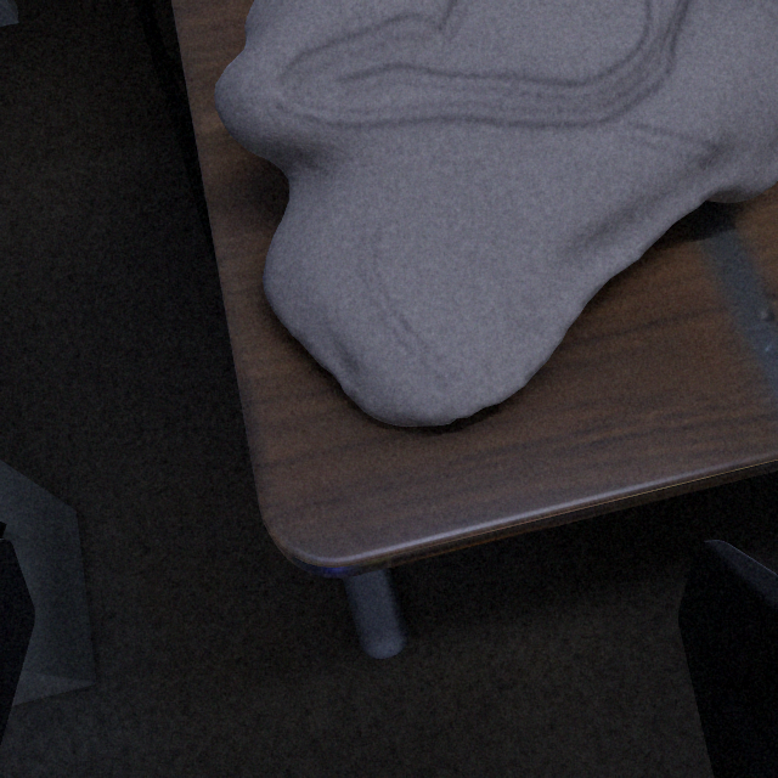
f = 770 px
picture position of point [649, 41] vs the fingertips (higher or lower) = higher
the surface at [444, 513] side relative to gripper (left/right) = right
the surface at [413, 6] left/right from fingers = right 1.3 cm
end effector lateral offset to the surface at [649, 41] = right 9.7 cm
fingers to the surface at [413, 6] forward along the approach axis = 23.3 cm
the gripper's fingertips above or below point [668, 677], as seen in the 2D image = above
